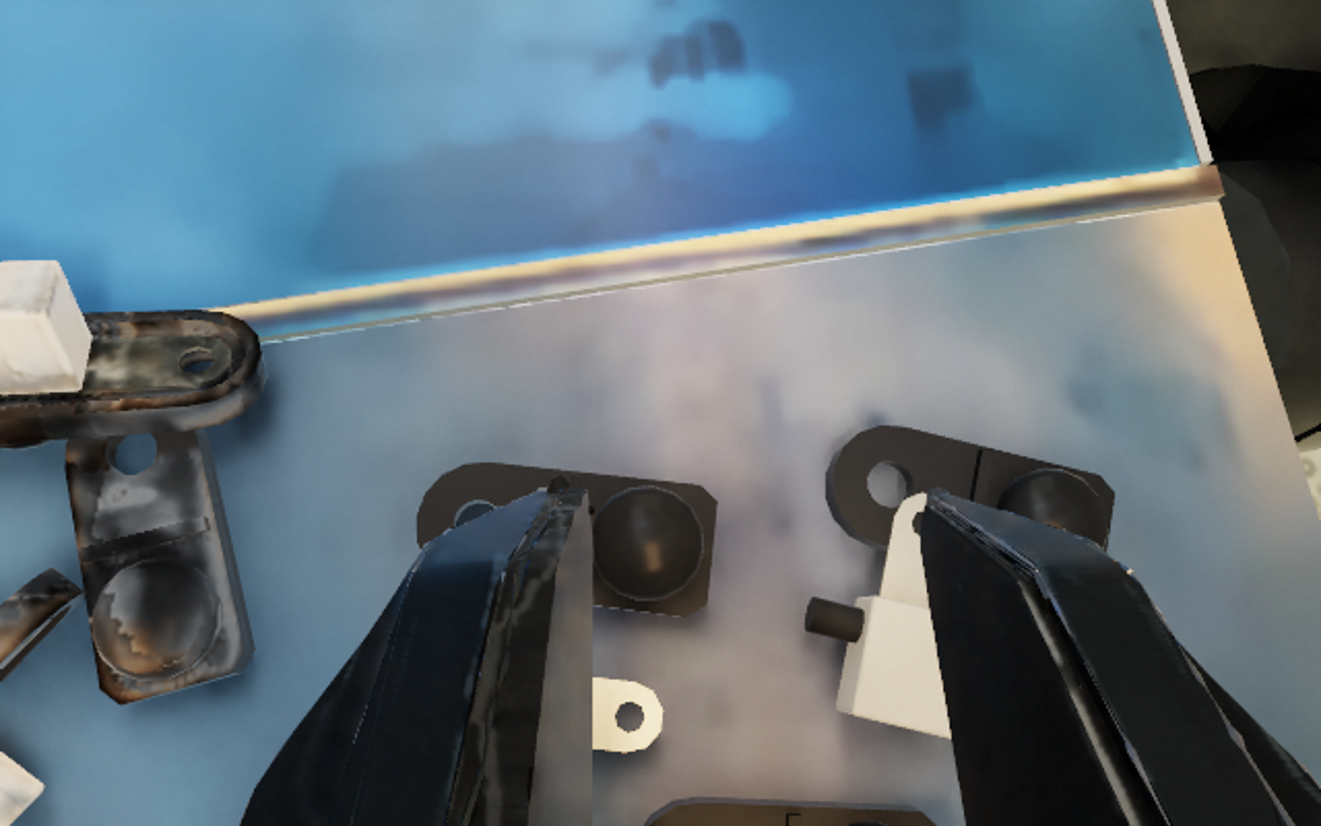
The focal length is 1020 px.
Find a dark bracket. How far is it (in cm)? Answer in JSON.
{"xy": [131, 548], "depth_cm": 14.3}
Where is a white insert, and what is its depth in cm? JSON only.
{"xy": [616, 694], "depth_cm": 14.5}
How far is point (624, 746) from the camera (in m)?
0.143
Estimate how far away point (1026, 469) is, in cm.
15.7
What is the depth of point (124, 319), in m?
0.149
